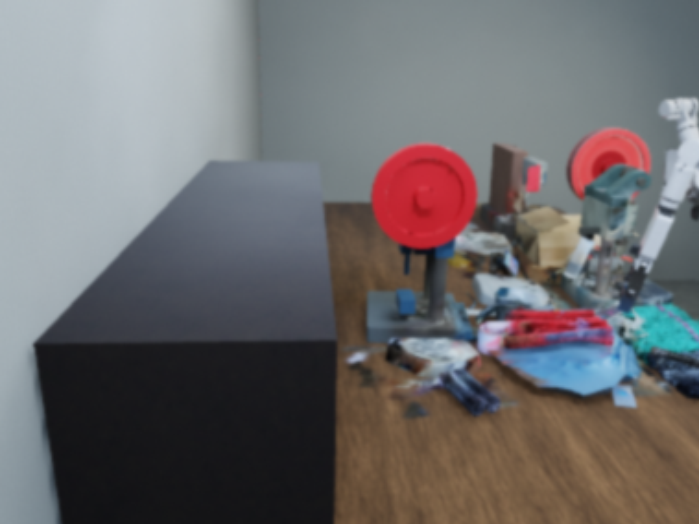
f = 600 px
Comparing pixel (225, 133) and the blue plastic bag at (581, 379), the smaller distance from the camera belongs to the blue plastic bag at (581, 379).
The camera's distance to the bench machine at (600, 196) comes out to 204 centimeters.
When pixel (213, 32) and pixel (489, 406) are compared by distance to the camera, the closer is pixel (489, 406).
The Euclidean distance from the bench machine at (600, 196) to the blue plastic bag at (581, 379) measures 76 centimeters.
In terms of distance to the camera, between pixel (605, 344) and pixel (467, 430) the larger belongs to pixel (605, 344).
